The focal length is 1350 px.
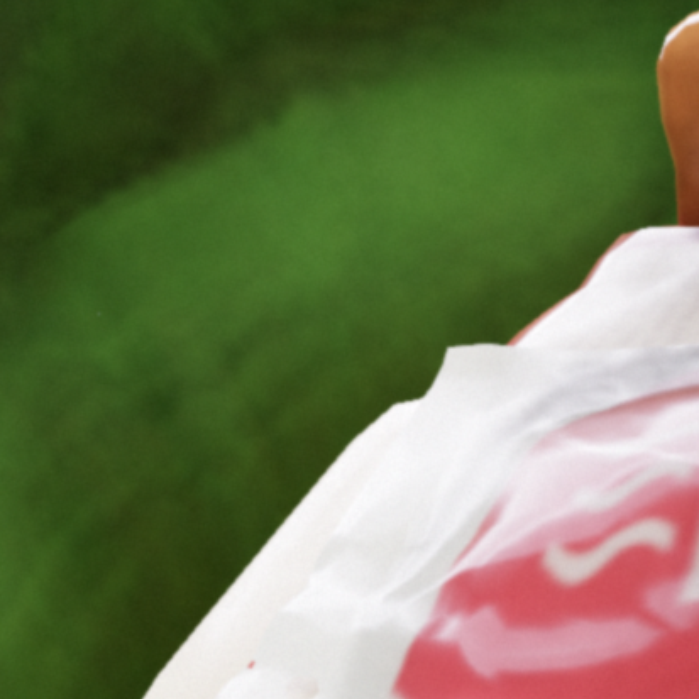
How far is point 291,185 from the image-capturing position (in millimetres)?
254

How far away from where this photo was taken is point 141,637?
24.4cm

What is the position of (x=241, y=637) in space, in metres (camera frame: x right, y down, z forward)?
(-0.013, 0.035, 0.163)

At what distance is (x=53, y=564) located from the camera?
0.231m

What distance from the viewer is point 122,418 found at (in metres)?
0.241

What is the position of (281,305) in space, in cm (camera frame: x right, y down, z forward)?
(-1.3, -0.8, 25.7)

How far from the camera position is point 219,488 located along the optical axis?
0.256 m

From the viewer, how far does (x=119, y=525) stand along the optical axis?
0.242 m

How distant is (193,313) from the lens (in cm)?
24.9

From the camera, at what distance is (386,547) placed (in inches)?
5.72

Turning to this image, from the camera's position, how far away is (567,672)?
10.5cm
